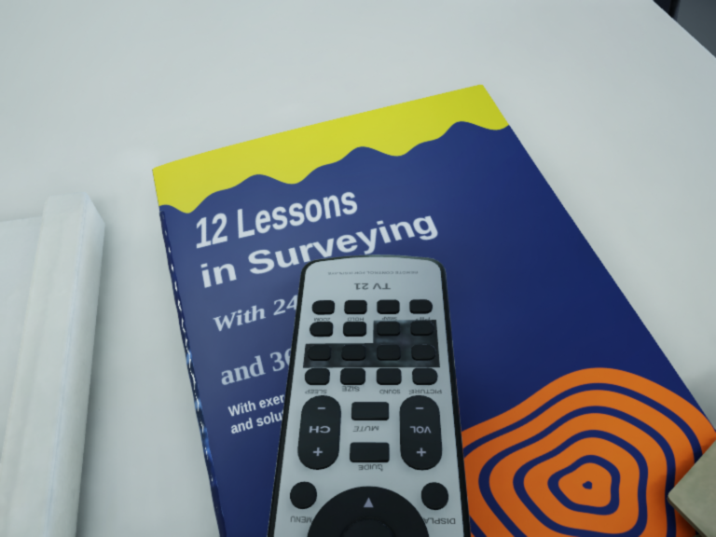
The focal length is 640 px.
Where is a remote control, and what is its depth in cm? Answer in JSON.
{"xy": [349, 467], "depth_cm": 16.6}
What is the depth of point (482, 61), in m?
0.432
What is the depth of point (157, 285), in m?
0.340
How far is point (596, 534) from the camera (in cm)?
21.7
